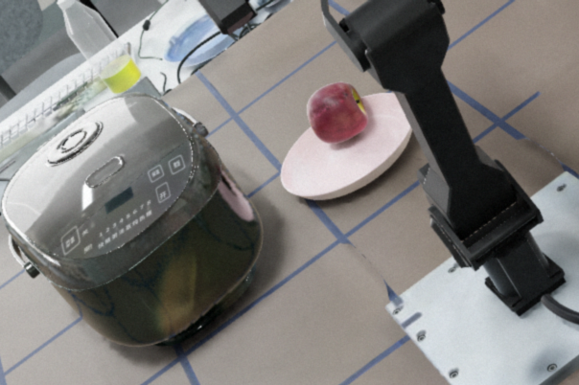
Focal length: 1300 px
Does the kitchen appliance at 98,225 surpass 0.1 m in width? Return a boolean. -> true
Which one is closer to the lens, the clear bottle at 84,35 or the dark red apple at 334,106, in this image? -> dark red apple
Can you tell whether the dark red apple at 334,106 is broader than 0.05 m? Return a boolean. -> true
